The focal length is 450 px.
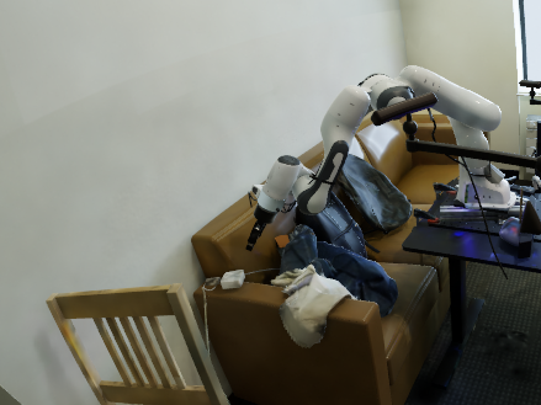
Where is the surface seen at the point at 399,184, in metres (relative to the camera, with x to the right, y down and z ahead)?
(0.784, -0.125, 2.683)

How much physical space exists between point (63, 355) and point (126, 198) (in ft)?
1.75

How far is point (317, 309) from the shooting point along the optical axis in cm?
132.5

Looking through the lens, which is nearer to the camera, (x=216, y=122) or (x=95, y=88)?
(x=95, y=88)

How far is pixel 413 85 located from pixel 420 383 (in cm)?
125.4

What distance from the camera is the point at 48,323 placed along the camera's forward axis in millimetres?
1209

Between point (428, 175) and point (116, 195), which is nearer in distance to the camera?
point (116, 195)

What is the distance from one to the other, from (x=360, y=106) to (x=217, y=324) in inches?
37.43

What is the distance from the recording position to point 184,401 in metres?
1.12

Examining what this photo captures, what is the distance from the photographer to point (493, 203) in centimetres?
144.7

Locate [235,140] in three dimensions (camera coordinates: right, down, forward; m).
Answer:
(-0.146, -0.258, 1.879)

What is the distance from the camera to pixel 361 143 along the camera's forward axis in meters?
2.46

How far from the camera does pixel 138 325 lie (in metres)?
1.07

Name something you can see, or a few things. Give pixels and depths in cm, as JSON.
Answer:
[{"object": "cream white cloth", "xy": [309, 330], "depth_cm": 130.4}, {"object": "dark gray bag", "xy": [375, 202], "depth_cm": 219.3}]

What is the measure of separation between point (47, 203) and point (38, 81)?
1.150 feet

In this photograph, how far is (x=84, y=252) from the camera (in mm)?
1322

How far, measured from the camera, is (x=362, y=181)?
225.4 cm

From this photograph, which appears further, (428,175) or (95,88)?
(428,175)
